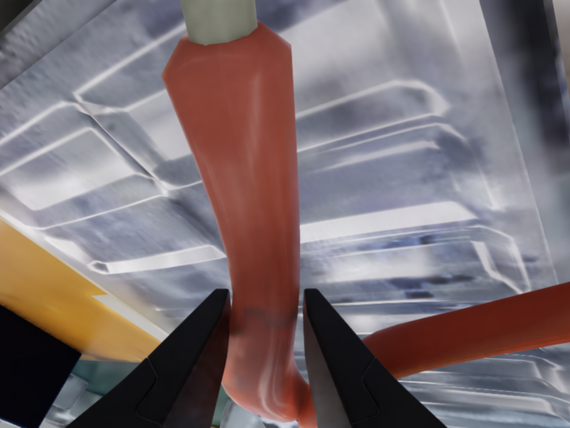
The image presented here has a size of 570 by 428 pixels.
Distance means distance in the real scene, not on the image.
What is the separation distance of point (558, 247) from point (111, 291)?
0.312 meters

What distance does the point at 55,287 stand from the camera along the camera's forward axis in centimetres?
55.2

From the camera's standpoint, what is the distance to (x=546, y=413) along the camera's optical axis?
0.305 m

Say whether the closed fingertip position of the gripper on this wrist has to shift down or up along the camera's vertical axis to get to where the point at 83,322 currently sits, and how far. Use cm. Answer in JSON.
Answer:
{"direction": "down", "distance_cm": 14.5}

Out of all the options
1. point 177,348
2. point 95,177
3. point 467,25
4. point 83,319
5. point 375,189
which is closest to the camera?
point 177,348

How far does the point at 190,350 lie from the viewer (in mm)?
88

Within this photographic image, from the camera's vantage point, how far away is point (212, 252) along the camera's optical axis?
0.252 meters

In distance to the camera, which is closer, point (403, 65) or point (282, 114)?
point (282, 114)

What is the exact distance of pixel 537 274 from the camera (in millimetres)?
184

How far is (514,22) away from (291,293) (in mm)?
95

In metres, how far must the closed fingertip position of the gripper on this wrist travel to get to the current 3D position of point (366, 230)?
0.090

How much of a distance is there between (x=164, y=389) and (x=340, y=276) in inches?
6.93

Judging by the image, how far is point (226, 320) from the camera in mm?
112

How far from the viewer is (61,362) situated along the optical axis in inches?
29.97

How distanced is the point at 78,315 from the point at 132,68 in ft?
1.869

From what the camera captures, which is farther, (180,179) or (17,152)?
(17,152)

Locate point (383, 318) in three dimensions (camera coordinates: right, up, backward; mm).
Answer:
(64, -68, -267)

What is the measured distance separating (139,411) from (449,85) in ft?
0.398

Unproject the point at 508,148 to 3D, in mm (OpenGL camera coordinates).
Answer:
(76, 22, -140)

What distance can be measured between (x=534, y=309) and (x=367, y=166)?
0.092m

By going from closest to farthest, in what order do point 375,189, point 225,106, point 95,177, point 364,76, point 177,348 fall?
point 225,106
point 177,348
point 364,76
point 375,189
point 95,177

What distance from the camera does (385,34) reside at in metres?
0.126

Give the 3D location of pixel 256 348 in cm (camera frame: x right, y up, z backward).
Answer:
(-0.8, -3.8, -11.5)

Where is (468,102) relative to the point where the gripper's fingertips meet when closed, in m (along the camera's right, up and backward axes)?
(0.062, 0.060, -0.010)

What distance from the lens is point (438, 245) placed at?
0.648 ft

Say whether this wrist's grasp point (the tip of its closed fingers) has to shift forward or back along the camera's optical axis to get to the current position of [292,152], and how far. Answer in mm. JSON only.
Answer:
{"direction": "back", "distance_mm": 47}

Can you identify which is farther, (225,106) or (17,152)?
(17,152)
